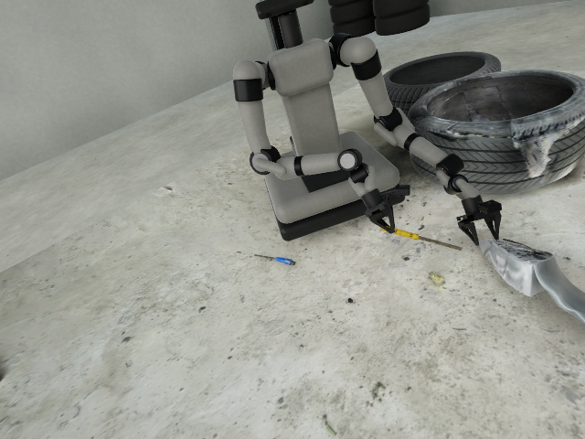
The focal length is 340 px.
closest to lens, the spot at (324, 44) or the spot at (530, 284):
the spot at (530, 284)
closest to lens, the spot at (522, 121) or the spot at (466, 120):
the spot at (522, 121)
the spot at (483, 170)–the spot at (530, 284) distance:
51 centimeters
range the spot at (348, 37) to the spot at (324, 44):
9 centimeters
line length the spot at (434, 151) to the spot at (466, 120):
74 centimeters
